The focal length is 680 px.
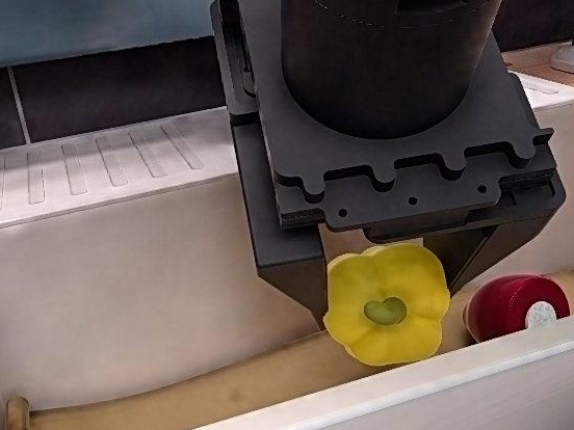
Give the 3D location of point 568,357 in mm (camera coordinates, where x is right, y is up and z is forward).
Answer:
(78, -40, 192)

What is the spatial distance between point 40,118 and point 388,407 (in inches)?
11.17

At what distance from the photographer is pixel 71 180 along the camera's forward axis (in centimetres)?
32.1

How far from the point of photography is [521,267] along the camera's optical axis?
0.392 m

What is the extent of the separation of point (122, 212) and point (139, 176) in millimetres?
25

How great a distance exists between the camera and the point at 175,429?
308 millimetres

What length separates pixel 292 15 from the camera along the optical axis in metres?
0.174

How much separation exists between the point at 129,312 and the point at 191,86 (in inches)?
5.92

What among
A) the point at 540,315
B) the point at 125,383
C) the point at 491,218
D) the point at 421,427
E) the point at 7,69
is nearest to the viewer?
the point at 421,427

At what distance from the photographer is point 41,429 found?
306 mm

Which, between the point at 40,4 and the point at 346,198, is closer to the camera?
the point at 346,198

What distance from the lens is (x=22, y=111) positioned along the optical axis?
14.85 inches

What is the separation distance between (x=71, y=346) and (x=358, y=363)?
13.7 centimetres

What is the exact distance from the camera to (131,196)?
29.8cm

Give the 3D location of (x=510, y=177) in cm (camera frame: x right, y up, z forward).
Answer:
(6.3, 1.1, 19.9)

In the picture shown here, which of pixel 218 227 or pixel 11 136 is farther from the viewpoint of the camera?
pixel 11 136

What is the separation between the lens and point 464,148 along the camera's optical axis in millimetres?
195

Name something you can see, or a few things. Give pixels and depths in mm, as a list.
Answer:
- yellow bell pepper (381, 294): 252 mm
